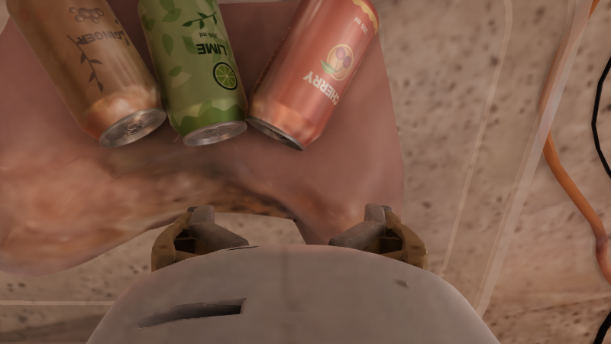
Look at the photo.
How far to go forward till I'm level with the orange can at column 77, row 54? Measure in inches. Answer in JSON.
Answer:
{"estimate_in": 1.9}
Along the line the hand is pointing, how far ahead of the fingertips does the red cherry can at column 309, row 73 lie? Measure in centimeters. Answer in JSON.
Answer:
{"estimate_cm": 5.9}
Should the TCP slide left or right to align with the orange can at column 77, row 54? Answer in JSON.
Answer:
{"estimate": "left"}
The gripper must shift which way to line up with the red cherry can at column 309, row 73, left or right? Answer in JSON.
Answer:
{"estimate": "right"}
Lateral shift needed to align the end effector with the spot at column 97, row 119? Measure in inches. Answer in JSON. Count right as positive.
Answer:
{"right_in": -5.2}
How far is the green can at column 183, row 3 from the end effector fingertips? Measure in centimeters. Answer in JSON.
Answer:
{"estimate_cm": 18.3}
